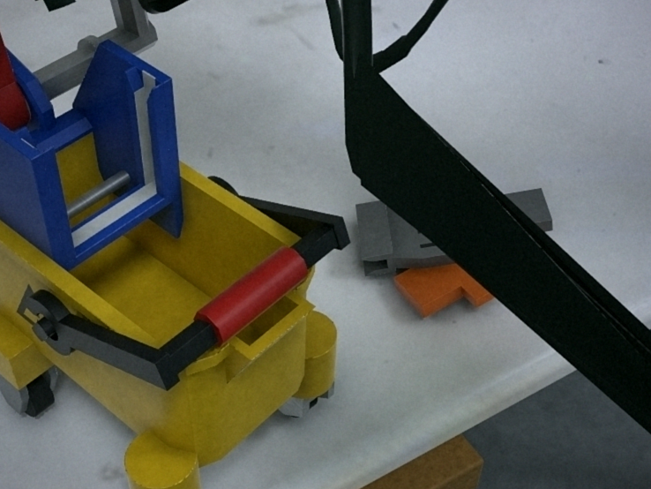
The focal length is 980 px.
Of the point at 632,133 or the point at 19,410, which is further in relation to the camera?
the point at 632,133

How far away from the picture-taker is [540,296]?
0.712 ft

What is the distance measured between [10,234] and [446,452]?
0.778 ft

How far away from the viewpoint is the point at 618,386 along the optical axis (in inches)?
8.72

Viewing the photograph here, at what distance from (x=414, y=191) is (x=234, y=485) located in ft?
0.862

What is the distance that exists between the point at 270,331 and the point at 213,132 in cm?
29.7

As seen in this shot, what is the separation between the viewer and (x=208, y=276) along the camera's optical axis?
1.437ft

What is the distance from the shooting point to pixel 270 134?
2.044 ft

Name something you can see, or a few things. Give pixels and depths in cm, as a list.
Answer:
- bail [114,352]: 33.8 cm

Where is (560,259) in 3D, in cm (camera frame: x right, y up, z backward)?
(5.2, -0.3, -21.5)

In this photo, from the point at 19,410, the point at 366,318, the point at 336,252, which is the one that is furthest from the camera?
the point at 336,252

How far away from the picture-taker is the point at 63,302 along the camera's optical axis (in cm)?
36.7

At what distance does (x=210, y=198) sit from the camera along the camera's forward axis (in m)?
0.400

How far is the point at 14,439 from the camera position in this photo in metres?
0.455

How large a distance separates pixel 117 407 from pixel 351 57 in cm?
23.8

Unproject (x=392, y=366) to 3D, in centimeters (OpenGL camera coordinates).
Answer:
(3.4, -6.1, -49.1)

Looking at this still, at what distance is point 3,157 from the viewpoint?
350 mm

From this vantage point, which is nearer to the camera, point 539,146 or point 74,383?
point 74,383
